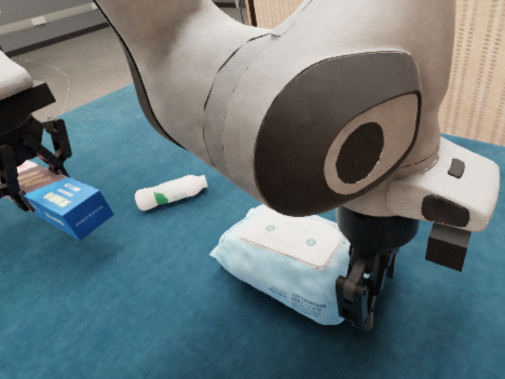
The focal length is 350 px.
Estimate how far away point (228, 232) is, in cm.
44.7
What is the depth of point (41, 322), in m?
0.451
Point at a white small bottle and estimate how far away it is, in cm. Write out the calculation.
Pixel: (157, 192)
Endpoints: (136, 202), (200, 182)
Span in the image = √((200 − 136)² + (202 − 182)²) = 67 px
Actual span ≈ 10.9 cm
Depth = focal length × actual span ÷ span in the image = 350 × 10.9 ÷ 67 = 56.9 cm
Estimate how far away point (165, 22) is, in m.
0.213
